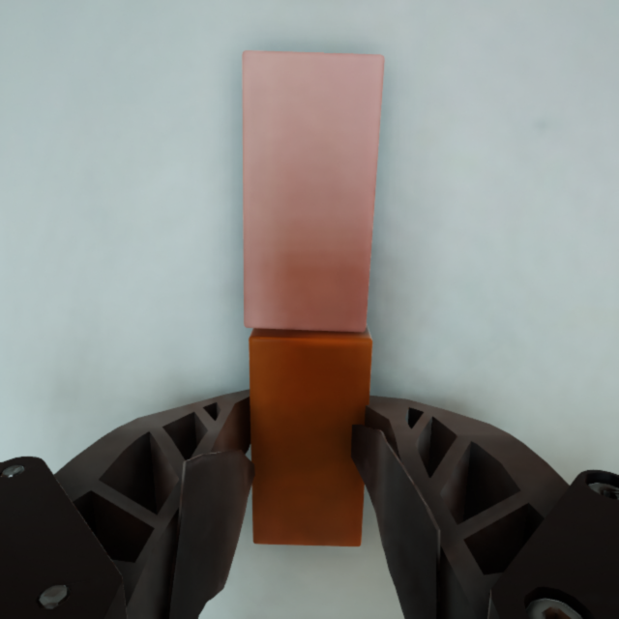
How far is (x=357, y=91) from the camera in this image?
0.298ft

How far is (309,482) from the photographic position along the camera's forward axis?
0.374 feet

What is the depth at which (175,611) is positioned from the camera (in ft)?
0.204

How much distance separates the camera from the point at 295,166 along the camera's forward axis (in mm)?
95

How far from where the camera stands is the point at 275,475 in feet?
0.373

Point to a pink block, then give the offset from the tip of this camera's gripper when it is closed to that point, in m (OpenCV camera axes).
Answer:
(298, 134), offset (-0.002, -0.064, -0.030)

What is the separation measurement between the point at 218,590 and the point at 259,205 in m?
0.071

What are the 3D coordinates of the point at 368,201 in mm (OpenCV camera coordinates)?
(12, -22, 97)

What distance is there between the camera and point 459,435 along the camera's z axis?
8.6 cm

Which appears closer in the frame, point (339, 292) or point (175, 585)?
point (175, 585)

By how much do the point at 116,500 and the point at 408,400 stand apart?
2.70 inches

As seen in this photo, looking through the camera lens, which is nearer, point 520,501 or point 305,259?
point 520,501

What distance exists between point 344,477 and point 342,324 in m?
0.038

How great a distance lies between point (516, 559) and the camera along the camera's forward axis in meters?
0.049

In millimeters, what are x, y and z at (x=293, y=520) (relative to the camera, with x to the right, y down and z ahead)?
(-4, 52, 117)

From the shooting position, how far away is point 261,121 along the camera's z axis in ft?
0.304

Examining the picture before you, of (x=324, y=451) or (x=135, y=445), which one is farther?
(x=324, y=451)

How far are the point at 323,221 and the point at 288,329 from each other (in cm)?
2.5
